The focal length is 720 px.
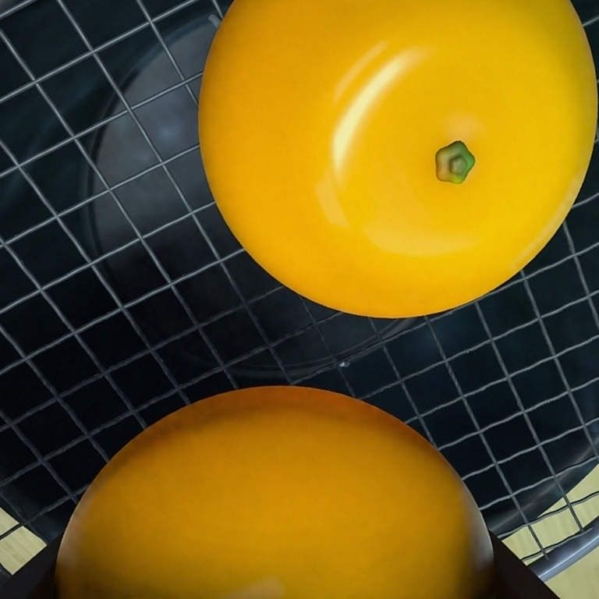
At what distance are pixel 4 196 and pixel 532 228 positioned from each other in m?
0.16

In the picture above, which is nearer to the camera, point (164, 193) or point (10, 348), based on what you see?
point (10, 348)

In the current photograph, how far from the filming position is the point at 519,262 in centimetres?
13.0

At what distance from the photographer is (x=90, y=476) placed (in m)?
0.24

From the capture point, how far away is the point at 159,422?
0.401 ft

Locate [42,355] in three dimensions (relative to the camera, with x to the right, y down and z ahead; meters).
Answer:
(-0.086, 0.019, 0.241)

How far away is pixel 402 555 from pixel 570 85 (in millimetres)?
78

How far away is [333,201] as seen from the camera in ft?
0.37

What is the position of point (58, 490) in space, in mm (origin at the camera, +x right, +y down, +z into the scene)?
(-74, 59, 221)

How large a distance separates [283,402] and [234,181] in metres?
0.04

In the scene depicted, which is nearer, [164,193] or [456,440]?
[456,440]

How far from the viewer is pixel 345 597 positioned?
3.80 inches

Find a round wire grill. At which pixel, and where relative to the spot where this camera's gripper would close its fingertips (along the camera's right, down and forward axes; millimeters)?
(560, 562), offset (91, 39, 101)

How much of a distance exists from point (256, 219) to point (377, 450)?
0.04 metres

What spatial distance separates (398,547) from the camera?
0.10 m

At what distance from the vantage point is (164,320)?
0.972 ft

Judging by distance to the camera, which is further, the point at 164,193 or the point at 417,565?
the point at 164,193

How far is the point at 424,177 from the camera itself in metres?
0.11
